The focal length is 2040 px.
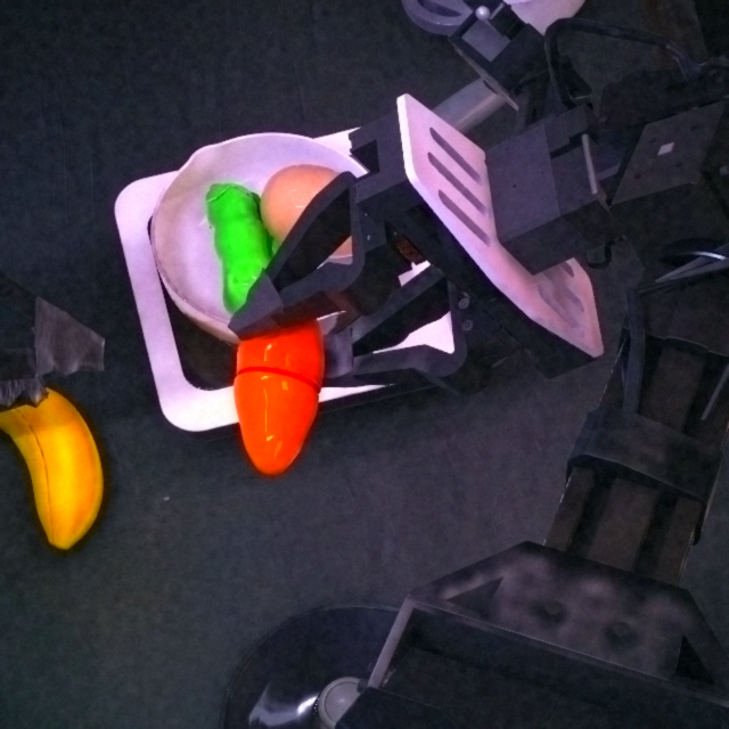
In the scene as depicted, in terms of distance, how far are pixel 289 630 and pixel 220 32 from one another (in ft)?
1.21

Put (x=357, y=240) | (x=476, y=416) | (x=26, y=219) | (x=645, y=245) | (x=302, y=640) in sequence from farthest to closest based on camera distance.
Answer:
(x=26, y=219) > (x=476, y=416) > (x=302, y=640) > (x=357, y=240) > (x=645, y=245)

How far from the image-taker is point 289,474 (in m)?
0.99

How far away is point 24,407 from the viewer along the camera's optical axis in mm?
981

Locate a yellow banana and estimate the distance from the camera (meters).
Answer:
(66, 492), 0.958 meters

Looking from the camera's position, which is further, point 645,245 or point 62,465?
point 62,465

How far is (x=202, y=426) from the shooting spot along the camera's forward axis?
0.97m

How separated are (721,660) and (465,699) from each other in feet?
0.24

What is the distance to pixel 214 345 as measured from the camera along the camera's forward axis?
0.99 m

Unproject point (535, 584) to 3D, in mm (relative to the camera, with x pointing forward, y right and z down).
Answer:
(582, 49, 63)

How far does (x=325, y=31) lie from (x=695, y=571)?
0.38 meters

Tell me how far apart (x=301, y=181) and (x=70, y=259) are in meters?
0.16

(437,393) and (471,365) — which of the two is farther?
(437,393)

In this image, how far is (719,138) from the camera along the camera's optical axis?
672 millimetres

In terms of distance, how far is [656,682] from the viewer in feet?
1.84

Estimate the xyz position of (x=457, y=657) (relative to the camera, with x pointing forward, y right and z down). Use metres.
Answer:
(0.585, 0.027, 0.084)

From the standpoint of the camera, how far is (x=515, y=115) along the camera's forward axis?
1.10 m

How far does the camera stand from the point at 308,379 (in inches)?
32.38
